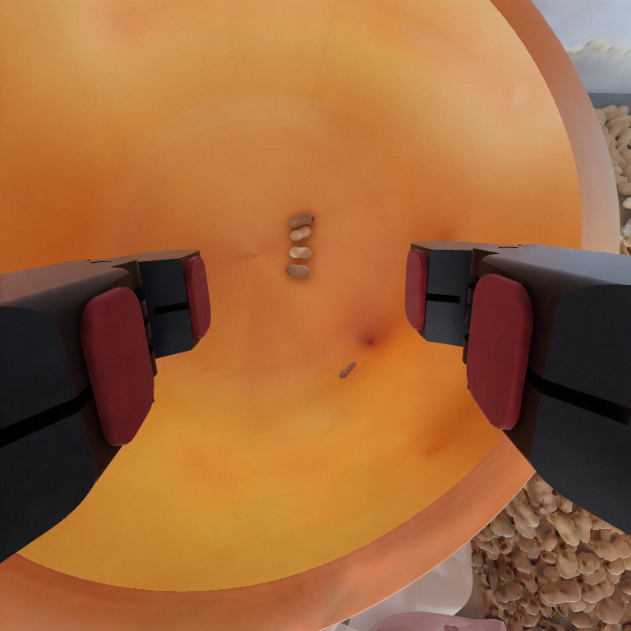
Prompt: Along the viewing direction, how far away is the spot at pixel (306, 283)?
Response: Approx. 0.394 m

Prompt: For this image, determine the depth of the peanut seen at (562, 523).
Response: Approx. 0.328 m

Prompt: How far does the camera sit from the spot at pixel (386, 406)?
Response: Approx. 0.276 m

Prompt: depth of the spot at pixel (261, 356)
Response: Approx. 0.384 m

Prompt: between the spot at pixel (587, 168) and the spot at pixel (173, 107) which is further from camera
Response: The spot at pixel (173, 107)

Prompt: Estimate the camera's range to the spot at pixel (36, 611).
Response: Approx. 0.141 m

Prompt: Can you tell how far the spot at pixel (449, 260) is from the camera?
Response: Approx. 0.126 m

